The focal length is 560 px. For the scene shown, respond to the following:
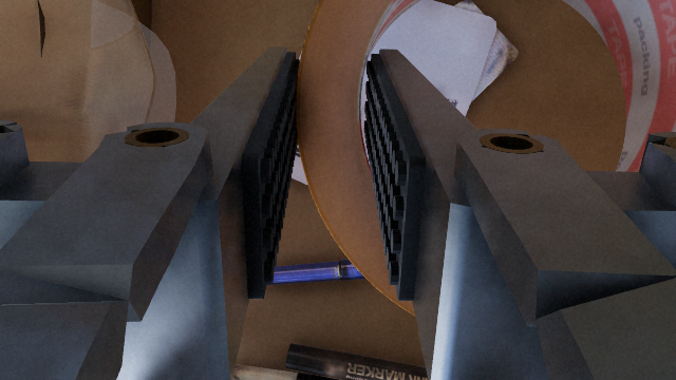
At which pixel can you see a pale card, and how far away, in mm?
[495, 61], 329 mm

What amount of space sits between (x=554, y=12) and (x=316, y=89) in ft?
0.89

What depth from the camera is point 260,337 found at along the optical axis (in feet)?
1.11

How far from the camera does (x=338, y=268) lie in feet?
1.06

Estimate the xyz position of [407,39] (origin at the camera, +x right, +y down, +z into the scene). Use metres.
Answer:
(0.041, -0.090, 0.335)

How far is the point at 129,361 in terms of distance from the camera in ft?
0.19

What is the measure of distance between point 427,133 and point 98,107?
9.66 inches

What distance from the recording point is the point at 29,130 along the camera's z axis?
269 mm

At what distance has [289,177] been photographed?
0.10 metres

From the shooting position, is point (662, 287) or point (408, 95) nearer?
point (662, 287)

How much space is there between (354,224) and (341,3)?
45 mm

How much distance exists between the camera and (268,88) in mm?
94

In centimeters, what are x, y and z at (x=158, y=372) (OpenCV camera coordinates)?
(-1.9, 1.9, 5.8)

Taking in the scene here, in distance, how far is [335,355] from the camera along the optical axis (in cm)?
31.7

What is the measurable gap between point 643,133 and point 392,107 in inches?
3.50

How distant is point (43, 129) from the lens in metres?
0.27

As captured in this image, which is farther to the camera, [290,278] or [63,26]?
[290,278]

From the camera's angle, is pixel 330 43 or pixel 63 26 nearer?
pixel 330 43
